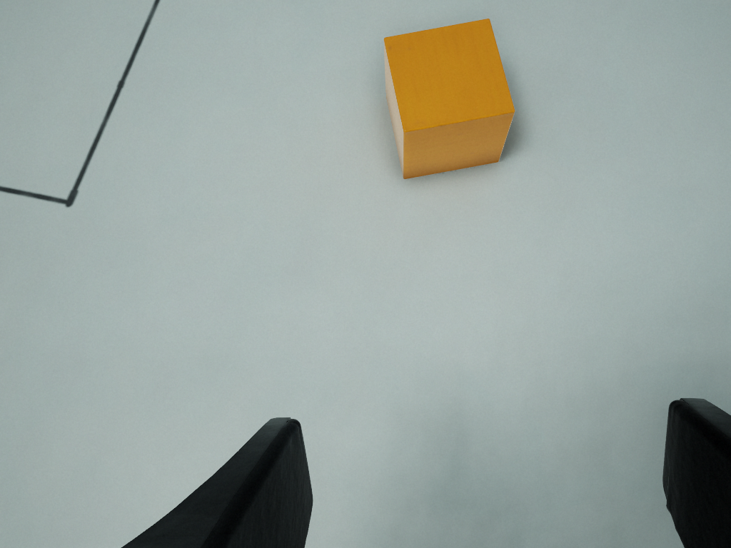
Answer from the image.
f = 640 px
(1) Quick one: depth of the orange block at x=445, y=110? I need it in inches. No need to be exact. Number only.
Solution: 9
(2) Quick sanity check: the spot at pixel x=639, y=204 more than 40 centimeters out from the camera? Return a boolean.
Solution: False
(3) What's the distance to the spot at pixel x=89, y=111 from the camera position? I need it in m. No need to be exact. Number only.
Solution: 0.28
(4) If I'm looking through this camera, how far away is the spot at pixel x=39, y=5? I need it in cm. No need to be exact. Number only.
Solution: 29
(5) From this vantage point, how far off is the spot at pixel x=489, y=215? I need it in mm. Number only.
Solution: 252
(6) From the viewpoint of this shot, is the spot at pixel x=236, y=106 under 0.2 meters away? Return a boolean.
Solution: False
